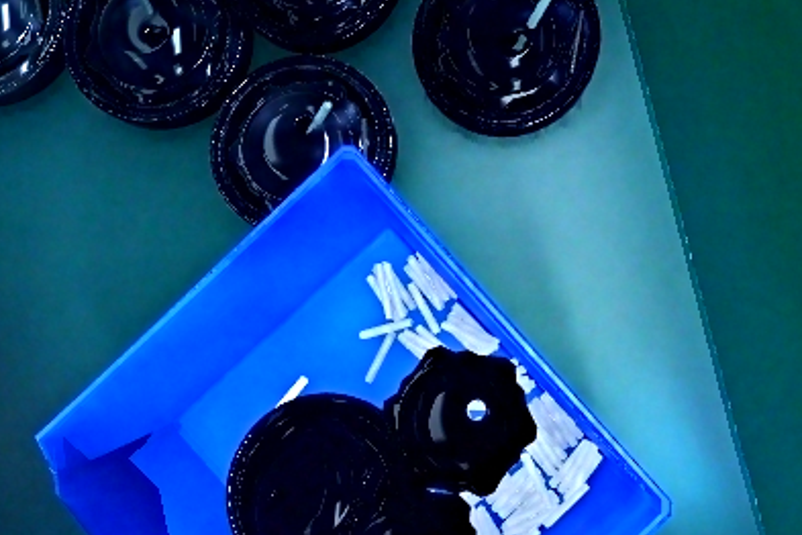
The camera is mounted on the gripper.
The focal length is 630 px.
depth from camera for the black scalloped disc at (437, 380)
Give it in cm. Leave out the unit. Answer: 19.0
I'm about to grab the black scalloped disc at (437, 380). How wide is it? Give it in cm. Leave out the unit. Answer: 4.9
